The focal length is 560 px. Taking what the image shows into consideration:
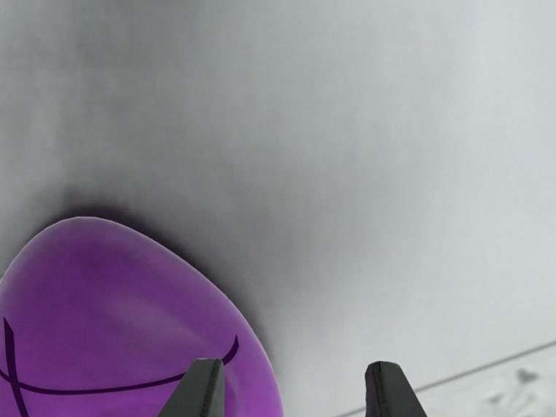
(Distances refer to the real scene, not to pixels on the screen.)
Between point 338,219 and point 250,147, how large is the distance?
3.7cm

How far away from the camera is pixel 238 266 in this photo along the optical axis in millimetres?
192

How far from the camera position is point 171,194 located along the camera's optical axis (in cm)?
17.9

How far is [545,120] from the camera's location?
159 millimetres

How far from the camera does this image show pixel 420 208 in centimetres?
17.6

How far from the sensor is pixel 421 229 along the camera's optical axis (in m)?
0.180

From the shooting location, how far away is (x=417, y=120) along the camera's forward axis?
161mm

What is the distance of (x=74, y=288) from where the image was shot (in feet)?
0.540

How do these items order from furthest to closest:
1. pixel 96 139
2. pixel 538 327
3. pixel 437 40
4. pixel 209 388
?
1. pixel 538 327
2. pixel 96 139
3. pixel 437 40
4. pixel 209 388

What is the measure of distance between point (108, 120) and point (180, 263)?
0.158 ft

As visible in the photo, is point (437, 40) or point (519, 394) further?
point (519, 394)

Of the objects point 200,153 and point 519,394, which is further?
point 519,394

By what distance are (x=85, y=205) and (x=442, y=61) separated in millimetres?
118

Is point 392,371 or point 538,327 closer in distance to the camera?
point 392,371

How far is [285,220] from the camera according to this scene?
0.181m

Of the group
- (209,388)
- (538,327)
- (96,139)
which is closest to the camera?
(209,388)

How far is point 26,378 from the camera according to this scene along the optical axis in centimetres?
17.8

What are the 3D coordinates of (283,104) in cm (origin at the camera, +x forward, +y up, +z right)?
(16.1, 3.0, 0.1)

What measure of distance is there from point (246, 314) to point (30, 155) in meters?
0.089

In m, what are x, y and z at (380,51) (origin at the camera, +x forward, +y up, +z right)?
(0.151, 0.043, 0.028)

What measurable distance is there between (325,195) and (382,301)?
0.046 m

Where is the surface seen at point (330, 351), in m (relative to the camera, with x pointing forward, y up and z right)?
(0.208, -0.051, 0.019)
